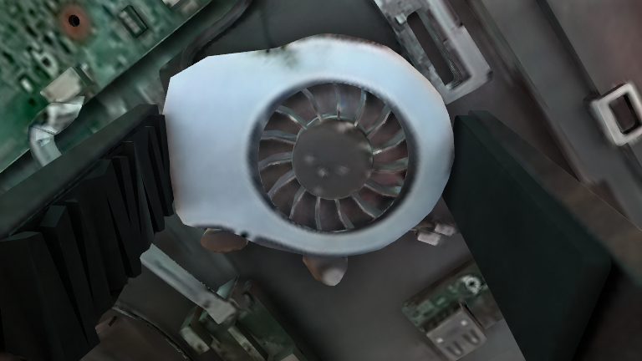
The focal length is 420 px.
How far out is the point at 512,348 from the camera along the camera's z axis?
0.129m

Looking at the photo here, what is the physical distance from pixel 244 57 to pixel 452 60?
0.050 m

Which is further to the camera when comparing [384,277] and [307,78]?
[384,277]

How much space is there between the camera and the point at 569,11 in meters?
0.088

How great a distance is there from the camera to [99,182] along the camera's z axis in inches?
2.28

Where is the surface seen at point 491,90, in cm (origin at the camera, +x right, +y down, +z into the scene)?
(4.4, -2.3, 10.6)

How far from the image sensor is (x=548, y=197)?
54 mm

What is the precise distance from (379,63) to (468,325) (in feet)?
0.270

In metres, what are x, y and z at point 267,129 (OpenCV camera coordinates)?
(-0.012, -0.011, 0.092)

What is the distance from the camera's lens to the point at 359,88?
0.089 metres

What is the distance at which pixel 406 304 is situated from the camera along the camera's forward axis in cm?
12.3

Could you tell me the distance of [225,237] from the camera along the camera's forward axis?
0.094 metres

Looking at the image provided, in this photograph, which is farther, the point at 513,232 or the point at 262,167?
the point at 262,167

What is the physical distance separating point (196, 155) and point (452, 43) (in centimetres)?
6.3

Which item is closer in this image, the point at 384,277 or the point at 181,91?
the point at 181,91

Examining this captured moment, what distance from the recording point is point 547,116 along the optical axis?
0.102 metres

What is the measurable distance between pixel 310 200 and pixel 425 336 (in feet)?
0.209

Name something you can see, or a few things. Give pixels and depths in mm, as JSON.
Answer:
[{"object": "cooling fan", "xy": [237, 142], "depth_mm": 83}]
